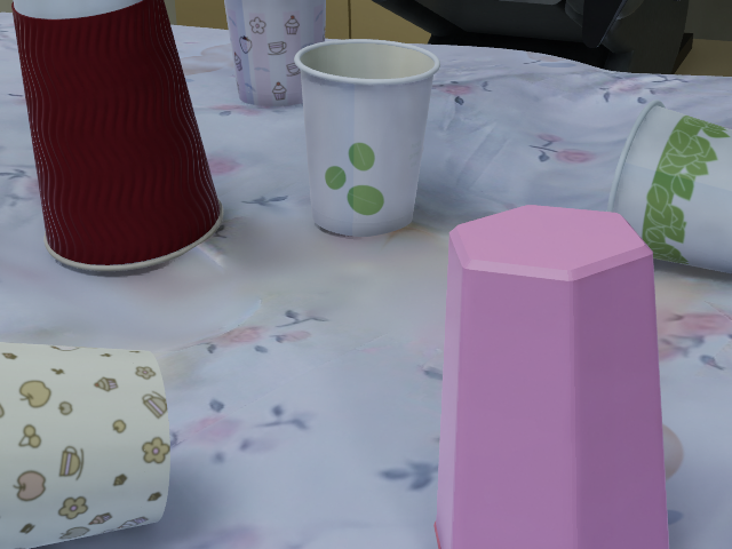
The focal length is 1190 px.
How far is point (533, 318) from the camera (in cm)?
29.4
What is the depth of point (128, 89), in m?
0.520
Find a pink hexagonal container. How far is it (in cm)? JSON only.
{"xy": [577, 412], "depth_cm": 29.7}
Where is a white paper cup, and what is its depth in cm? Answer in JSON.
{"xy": [348, 98], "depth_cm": 53.8}
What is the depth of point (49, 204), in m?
0.553
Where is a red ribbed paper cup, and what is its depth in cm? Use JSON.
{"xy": [143, 191], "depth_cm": 54.0}
